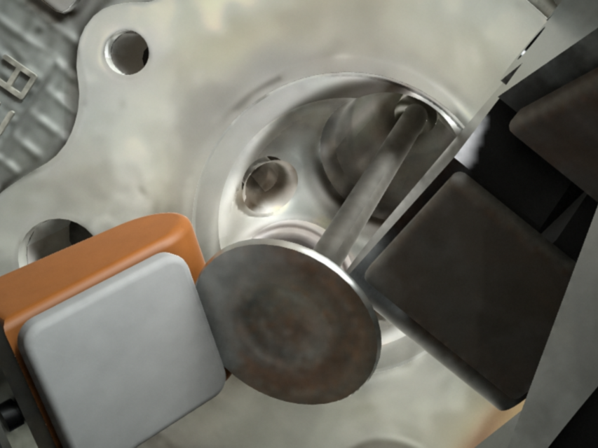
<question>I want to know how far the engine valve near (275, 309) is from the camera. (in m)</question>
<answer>0.116 metres</answer>
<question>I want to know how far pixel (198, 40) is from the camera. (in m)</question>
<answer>0.146 metres</answer>
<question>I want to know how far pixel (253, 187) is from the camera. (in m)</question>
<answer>0.162 metres</answer>
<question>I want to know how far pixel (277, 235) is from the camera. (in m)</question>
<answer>0.163 metres</answer>
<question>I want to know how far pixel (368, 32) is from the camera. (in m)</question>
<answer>0.145 metres</answer>
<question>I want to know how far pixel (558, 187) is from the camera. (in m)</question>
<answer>0.101 metres</answer>
